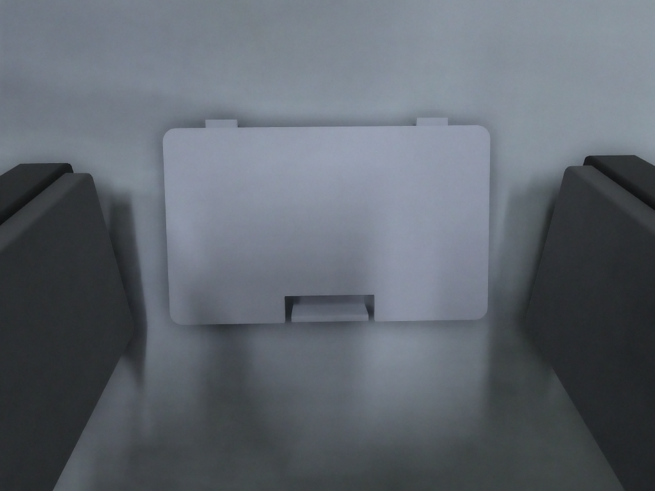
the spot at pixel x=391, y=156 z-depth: 0.072 meters
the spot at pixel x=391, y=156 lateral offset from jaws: right: 0.010 meters
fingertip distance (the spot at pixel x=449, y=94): 0.032 meters
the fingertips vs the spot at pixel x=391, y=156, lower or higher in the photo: lower
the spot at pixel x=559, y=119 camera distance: 0.076 meters
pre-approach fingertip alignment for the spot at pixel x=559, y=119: right: 0.037 meters, up: 0.015 meters
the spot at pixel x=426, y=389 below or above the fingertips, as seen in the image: below
